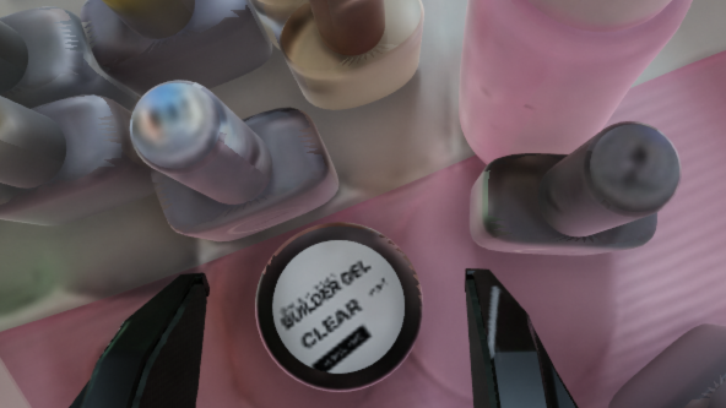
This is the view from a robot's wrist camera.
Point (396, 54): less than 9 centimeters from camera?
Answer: No
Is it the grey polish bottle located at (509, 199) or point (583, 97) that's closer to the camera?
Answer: Point (583, 97)
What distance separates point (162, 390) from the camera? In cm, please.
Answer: ~10.7 centimeters
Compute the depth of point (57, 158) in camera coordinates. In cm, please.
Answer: ~14.3 centimeters
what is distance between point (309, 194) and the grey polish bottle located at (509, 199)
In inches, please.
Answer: ~1.8 inches
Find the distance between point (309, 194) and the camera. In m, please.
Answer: ~0.151 meters
